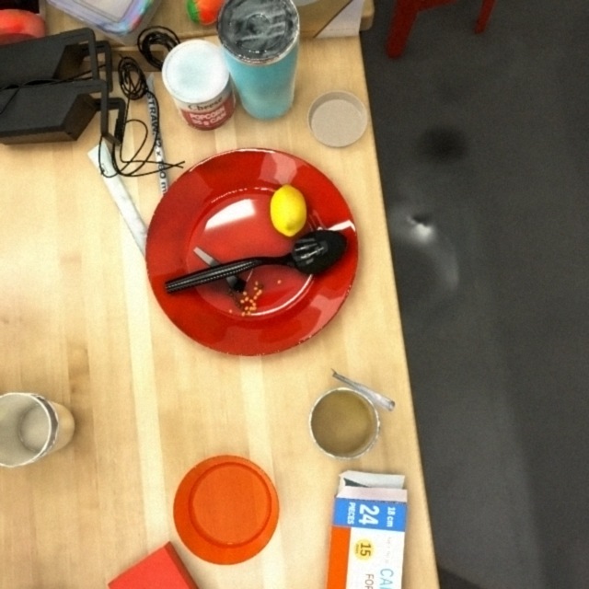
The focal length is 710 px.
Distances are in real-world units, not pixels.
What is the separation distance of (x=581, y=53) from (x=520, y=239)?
0.56 meters

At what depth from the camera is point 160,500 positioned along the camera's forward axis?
0.84 m

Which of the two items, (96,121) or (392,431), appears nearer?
(392,431)

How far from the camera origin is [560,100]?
6.437 ft

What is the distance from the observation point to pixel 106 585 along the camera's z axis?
2.728ft

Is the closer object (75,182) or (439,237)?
(75,182)

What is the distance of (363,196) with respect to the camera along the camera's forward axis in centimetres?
89.8

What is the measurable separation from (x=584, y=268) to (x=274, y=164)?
1.29 metres

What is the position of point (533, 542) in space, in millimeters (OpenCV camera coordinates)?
(603, 626, 1797)

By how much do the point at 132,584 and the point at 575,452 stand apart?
1.37 m

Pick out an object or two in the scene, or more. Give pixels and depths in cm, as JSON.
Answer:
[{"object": "orange bowl", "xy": [242, 515], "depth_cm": 83.7}, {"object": "popcorn tub", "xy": [223, 110], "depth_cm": 88.4}, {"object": "cup", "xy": [68, 430], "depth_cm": 83.0}, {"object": "black serving spoon", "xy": [314, 256], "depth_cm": 88.0}, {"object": "can", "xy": [352, 413], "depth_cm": 85.2}]

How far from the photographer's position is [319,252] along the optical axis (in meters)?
0.88

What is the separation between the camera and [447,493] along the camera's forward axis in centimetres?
181.7

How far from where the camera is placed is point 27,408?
32.85 inches

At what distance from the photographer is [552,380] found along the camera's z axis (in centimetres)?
185.4

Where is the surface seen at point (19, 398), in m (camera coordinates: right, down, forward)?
(-0.303, 0.114, 0.785)

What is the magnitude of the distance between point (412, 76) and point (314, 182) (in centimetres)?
122.8

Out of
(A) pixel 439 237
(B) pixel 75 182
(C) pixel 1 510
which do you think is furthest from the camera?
(A) pixel 439 237
